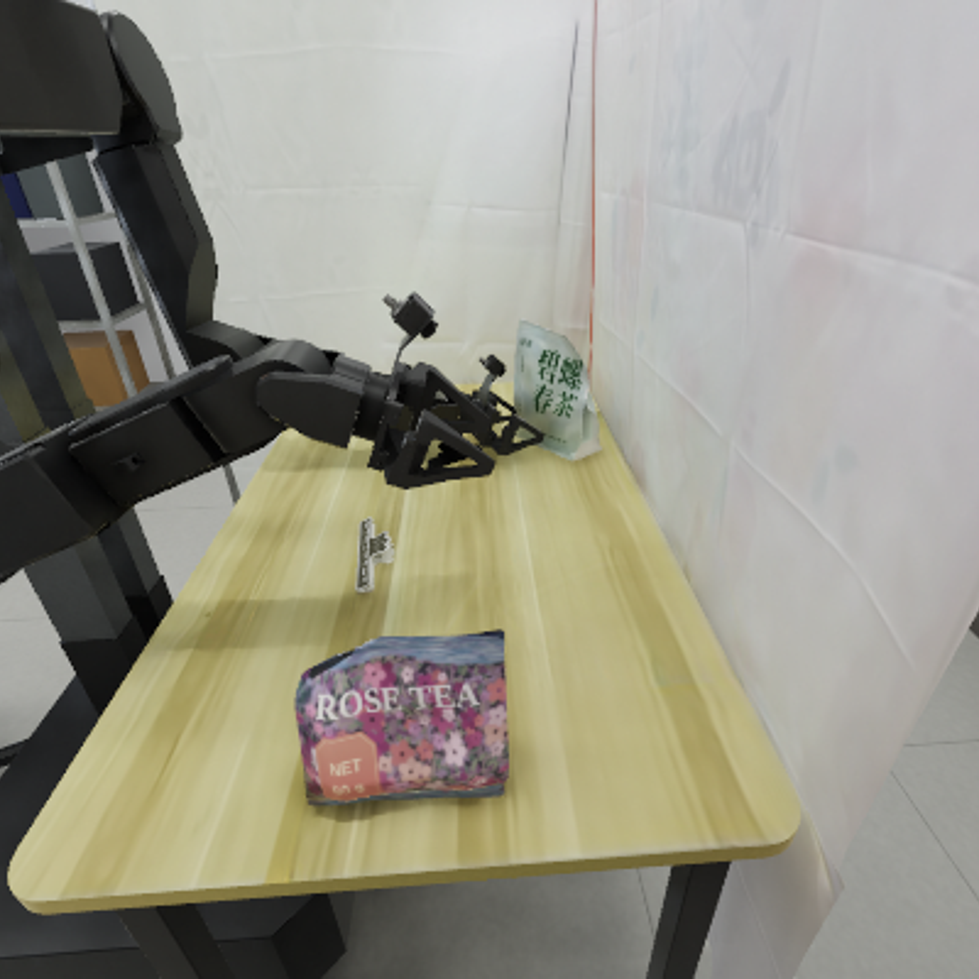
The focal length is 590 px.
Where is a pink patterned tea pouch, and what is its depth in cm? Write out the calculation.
Pixel: (436, 747)
Endpoints: (296, 723), (506, 712)
Span in the image = sqrt((506 - 296)^2 + (723 - 712)^2) = 210 px
True span: about 15.8 cm
Distance from the camera = focal length * true span / span in the image = 590 * 15.8 / 210 = 44.4 cm
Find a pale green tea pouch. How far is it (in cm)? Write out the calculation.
Pixel: (537, 373)
Endpoints: (538, 325), (565, 457)
Span in the image = sqrt((565 - 538)^2 + (457 - 325)^2) = 135 px
True span: about 21.8 cm
Distance from the camera = focal length * true span / span in the image = 590 * 21.8 / 135 = 95.3 cm
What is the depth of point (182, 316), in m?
0.817
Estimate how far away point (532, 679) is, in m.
0.578
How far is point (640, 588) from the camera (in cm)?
69.3
